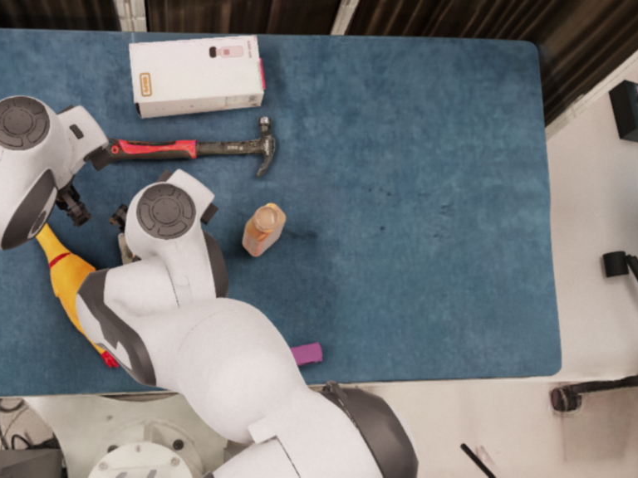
Report the depth value at the white box located at column 154, row 72. Roughly is fine.

1.5m.

Quick one: depth of pixel column 214, row 5? Roughly is fine.

1.7m.

what depth is pixel column 65, row 313 at
Roughly is fine.

1.4m.

distance from camera to pixel column 278, row 219? Roughly is fine.

1.4m.

depth from camera for pixel column 46, row 41
Roughly is fine.

1.5m.

From the camera, how far is pixel column 233, row 94? Roughly is fine.

1.5m.

Which of pixel column 214, row 402 and pixel column 536, row 239 is at the front, depth-wise?

Pixel column 214, row 402.

